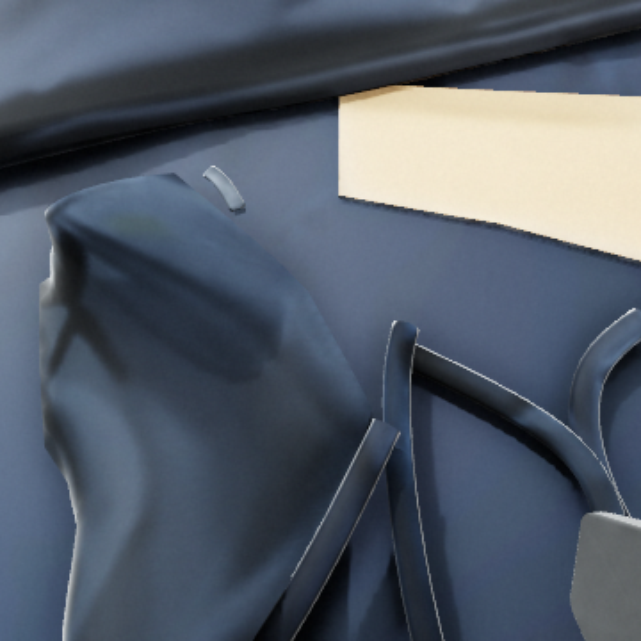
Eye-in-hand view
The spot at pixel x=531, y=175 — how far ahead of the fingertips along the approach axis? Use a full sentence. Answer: The fingertips would draw level with the spot at pixel x=531, y=175 after a forward move of 10.0 cm.
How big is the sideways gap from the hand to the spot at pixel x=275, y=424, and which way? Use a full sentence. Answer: Centering the tool tip on the spot at pixel x=275, y=424 calls for a sideways translation of 1.4 cm to the right.
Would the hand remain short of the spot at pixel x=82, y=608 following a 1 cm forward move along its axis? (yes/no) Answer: yes
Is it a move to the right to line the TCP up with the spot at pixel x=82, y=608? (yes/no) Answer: no
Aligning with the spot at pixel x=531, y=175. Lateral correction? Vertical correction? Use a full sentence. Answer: The planar move that aligns the end effector with the spot at pixel x=531, y=175 is 8.4 cm to the right and 4.7 cm up.
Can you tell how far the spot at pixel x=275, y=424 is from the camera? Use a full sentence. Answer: The spot at pixel x=275, y=424 has a depth from the camera of 13.9 cm.
